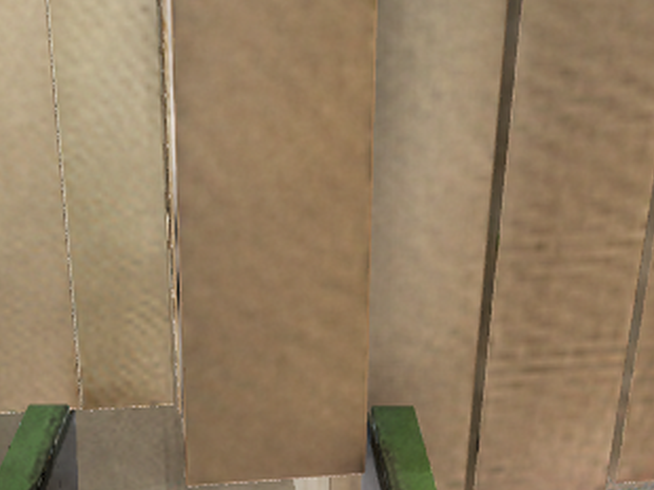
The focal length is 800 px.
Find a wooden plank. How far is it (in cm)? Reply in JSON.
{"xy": [271, 49], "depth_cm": 11.1}
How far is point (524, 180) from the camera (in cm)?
14.4
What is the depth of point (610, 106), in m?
0.142
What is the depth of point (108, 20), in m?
0.213
